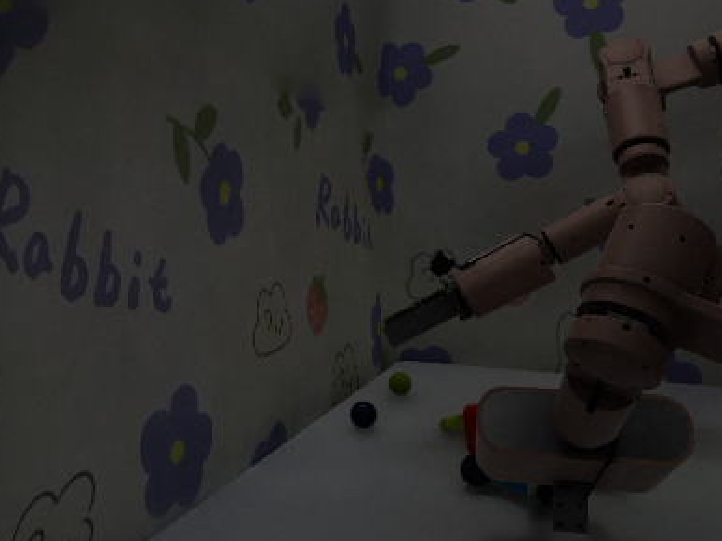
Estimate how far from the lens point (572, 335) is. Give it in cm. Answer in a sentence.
The camera depth at point (572, 335) is 51.8 centimetres.
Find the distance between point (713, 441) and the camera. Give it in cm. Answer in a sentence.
The camera sees point (713, 441) at a depth of 105.7 centimetres.
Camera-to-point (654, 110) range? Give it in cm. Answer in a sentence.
Point (654, 110) has a depth from the camera of 108.6 centimetres.
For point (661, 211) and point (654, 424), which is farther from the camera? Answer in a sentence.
Of point (661, 211) and point (654, 424), the more distant from the viewpoint is point (654, 424).
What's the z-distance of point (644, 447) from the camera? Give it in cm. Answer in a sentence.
Relative to the camera, point (644, 447) sits at a depth of 63.9 centimetres.
